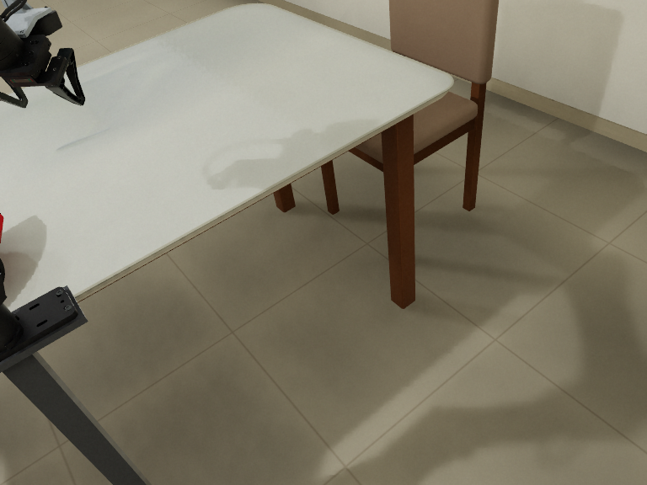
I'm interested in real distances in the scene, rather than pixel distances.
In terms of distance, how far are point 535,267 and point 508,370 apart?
43.6 centimetres

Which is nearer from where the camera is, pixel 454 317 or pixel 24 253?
pixel 24 253

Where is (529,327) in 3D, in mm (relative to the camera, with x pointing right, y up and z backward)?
(639, -263, -1651)

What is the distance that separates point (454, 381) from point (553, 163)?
1139 millimetres

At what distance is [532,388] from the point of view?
1.503 m

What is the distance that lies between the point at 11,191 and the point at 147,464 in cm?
82.8

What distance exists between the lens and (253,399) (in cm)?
159.0

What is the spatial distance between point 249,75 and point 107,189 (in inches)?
19.85

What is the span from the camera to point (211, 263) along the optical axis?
203.9cm

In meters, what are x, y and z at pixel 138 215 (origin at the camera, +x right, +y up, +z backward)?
(-0.351, 0.050, -1.011)

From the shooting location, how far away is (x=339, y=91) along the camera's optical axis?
1261mm

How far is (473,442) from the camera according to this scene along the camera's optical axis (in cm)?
141.4

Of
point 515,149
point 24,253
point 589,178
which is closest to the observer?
point 24,253

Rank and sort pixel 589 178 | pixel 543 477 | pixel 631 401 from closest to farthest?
pixel 543 477
pixel 631 401
pixel 589 178

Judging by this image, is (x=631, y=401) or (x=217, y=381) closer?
(x=631, y=401)

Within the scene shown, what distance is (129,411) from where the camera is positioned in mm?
1615

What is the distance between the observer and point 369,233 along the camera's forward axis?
2.046 m

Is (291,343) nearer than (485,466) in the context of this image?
No

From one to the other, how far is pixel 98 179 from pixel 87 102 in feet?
1.264

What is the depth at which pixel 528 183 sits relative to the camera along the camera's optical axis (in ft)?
7.011

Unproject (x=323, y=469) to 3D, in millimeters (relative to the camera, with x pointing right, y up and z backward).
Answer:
(1, -603, -1413)

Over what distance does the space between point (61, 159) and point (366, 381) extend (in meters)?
1.013

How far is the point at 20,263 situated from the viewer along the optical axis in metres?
0.953
